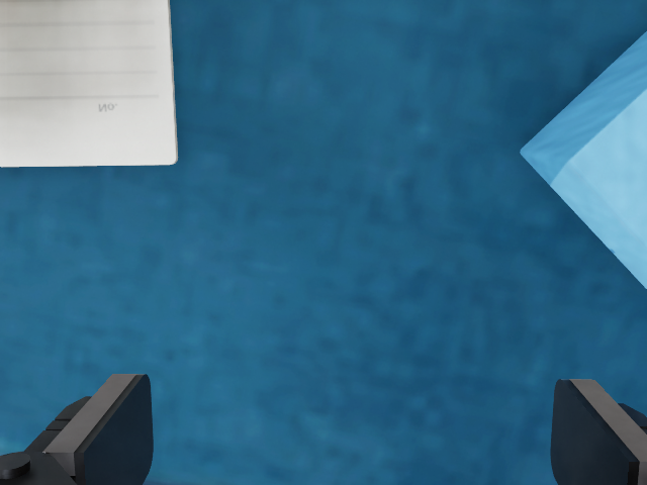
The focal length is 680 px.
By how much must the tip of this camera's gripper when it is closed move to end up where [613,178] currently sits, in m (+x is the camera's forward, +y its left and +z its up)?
(0.034, -0.072, 0.054)

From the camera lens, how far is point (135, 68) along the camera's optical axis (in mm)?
233

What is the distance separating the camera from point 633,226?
0.187 metres

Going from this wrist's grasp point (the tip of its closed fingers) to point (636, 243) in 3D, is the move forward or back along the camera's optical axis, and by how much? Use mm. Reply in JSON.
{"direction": "forward", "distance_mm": 44}

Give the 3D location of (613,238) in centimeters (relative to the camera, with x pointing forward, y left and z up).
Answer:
(22.0, -9.3, 0.1)

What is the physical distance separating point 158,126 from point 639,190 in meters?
0.154

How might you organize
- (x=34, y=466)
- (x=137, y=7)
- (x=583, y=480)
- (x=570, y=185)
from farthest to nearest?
(x=137, y=7)
(x=570, y=185)
(x=583, y=480)
(x=34, y=466)

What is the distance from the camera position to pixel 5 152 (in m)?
0.239

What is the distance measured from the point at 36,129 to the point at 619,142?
0.187 metres

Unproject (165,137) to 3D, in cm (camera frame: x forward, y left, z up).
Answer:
(23.7, 5.5, 3.6)

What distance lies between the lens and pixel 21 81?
234mm

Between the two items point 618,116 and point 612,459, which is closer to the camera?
point 612,459

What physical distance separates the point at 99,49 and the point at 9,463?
16.7 centimetres

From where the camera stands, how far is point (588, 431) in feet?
0.403

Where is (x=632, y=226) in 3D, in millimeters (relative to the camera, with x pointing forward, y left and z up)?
(187, -85, 4)

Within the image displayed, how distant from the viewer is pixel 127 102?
0.772 feet

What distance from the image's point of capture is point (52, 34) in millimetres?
232

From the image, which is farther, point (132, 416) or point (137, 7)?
point (137, 7)

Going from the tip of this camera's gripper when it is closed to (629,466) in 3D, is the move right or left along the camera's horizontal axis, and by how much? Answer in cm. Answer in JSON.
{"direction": "right", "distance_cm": 4.1}

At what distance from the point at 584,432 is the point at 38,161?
197mm

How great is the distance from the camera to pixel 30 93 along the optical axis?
235mm

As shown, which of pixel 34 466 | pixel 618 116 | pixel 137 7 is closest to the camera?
pixel 34 466

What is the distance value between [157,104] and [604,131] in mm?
143

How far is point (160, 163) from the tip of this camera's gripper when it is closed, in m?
0.126

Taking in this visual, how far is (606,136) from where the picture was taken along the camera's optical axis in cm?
18.3

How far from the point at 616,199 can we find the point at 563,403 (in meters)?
0.073
